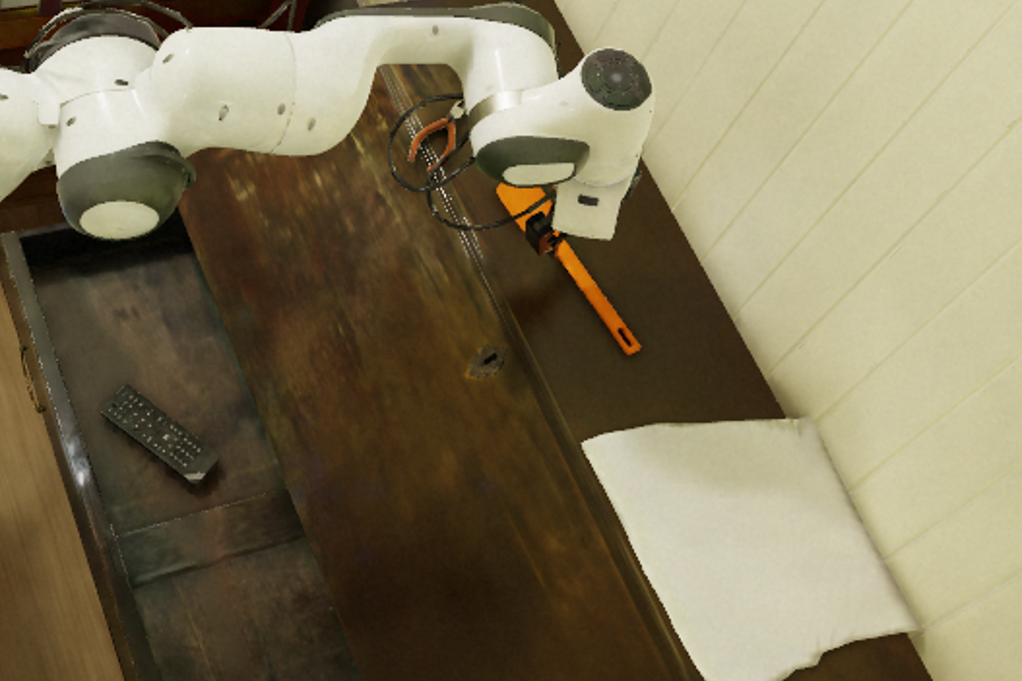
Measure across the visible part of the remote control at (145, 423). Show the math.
Actual size: about 16.2 cm
Endpoints: (111, 397), (209, 473)
Size in pixels = sqrt((209 - 111)^2 + (473 - 397)^2) = 124 px
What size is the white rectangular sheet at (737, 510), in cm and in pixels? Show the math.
Actual size: about 29.1 cm
Endpoints: (692, 423), (816, 663)
Size in pixels = sqrt((816 - 692)^2 + (663 - 423)^2) = 270 px
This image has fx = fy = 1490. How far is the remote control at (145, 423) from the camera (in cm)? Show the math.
Depth = focal length * actual size / size in pixels = 1490 * 16.2 / 124 = 194.7 cm
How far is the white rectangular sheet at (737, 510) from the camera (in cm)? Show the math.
Depth = focal length * actual size / size in pixels = 1490 * 29.1 / 270 = 160.6 cm
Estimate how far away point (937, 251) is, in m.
1.50
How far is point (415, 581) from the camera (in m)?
1.69
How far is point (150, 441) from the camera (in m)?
1.90
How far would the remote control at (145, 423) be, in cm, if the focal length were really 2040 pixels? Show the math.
Depth = focal length * actual size / size in pixels = 2040 * 16.2 / 124 = 266.5 cm
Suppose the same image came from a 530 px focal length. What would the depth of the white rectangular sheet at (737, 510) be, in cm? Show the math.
Depth = focal length * actual size / size in pixels = 530 * 29.1 / 270 = 57.1 cm
